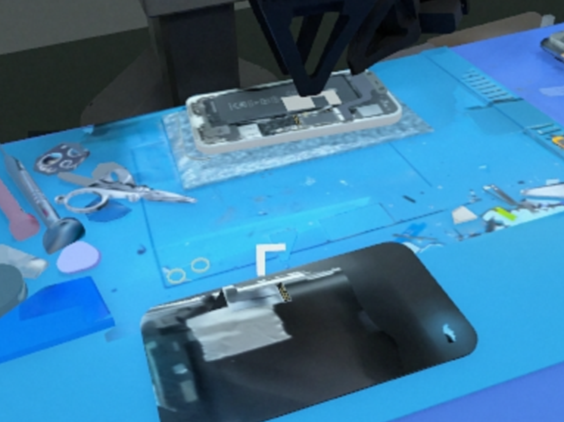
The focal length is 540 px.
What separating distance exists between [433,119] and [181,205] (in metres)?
0.188

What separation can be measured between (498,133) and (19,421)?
33.0 cm

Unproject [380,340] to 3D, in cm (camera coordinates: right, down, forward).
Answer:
(4.4, 5.8, 24.9)

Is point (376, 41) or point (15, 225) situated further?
point (376, 41)

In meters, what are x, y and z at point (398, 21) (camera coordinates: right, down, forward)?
(0.090, -0.148, 0.437)

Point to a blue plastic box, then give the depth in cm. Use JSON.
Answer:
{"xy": [15, 333], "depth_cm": 25.0}

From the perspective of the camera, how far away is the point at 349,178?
0.343 meters

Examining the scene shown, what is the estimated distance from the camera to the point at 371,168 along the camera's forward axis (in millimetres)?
350

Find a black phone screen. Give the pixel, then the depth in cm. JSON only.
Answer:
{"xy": [280, 359], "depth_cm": 24.1}

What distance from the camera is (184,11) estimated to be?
82.3 cm

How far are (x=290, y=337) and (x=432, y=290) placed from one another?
74 millimetres

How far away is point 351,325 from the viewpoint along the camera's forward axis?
0.836 ft

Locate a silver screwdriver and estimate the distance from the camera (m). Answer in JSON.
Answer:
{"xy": [59, 238], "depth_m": 0.295}

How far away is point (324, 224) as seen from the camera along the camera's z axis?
312mm

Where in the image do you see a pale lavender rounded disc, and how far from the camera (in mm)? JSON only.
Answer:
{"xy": [84, 258], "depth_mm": 286}

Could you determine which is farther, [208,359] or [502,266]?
[502,266]

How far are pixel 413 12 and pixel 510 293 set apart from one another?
0.254 meters

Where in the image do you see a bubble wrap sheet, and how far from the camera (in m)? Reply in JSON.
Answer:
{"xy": [195, 161], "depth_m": 0.356}

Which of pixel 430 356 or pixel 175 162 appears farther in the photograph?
pixel 175 162

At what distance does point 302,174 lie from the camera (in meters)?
0.347

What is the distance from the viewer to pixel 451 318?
0.846ft

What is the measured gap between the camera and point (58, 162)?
1.172 ft
